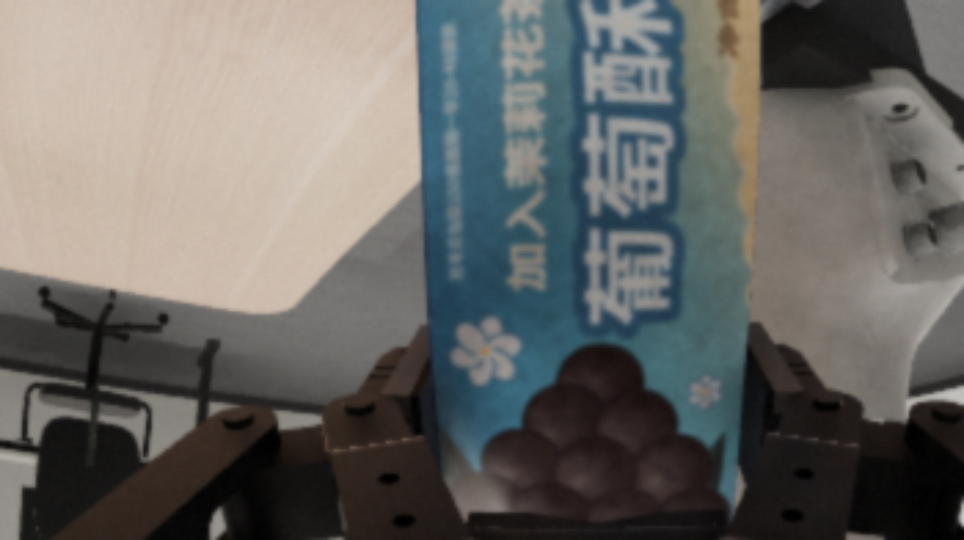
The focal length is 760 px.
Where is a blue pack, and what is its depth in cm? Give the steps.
Position in the image: (588, 271)
Edge pixels: (418, 88), (759, 61)
Apparent size = √((759 − 418)² + (88 − 61)²) = 342 px
Real size ≈ 5.3 cm
Depth = focal length × real size ÷ apparent size = 760 × 5.3 ÷ 342 = 11.8 cm
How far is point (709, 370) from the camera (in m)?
0.126
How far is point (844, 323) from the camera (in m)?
0.282
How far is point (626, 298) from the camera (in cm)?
12.1
